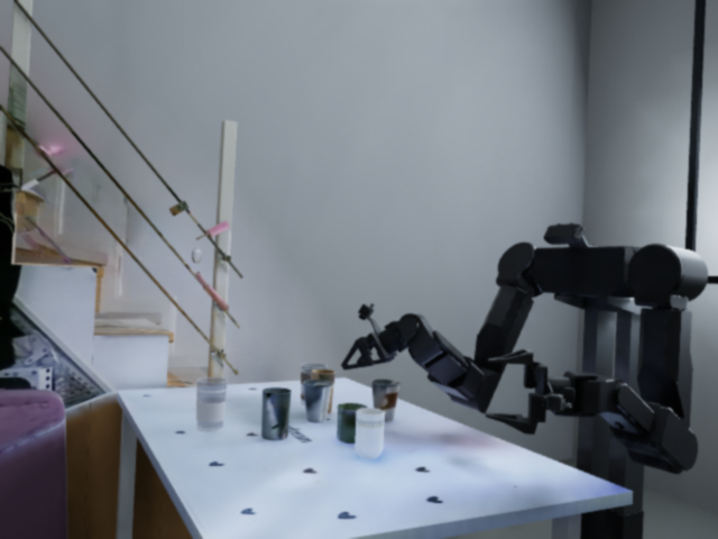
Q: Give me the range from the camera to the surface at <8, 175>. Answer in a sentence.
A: The distance between the lens and the surface at <8, 175> is 1.62 metres.
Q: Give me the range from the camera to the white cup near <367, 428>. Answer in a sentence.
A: The distance between the lens and the white cup near <367, 428> is 1.22 metres.
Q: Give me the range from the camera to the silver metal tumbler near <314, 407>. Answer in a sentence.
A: The distance between the lens and the silver metal tumbler near <314, 407> is 1.51 metres.
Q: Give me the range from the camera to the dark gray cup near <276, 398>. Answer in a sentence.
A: The distance between the lens and the dark gray cup near <276, 398> is 1.34 metres.
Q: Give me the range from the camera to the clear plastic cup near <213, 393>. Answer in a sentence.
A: The distance between the lens and the clear plastic cup near <213, 393> is 1.38 metres.
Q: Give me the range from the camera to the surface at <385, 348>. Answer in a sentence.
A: The distance between the lens and the surface at <385, 348> is 1.30 metres.
